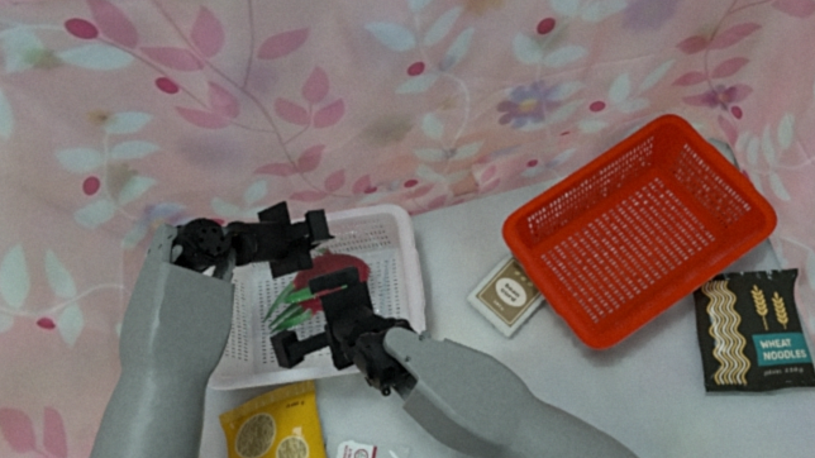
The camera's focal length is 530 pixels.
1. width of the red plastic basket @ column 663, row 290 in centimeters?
around 25.6 cm
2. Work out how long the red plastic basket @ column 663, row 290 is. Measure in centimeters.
around 36.8 cm
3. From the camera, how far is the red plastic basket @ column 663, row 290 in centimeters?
around 87.0 cm
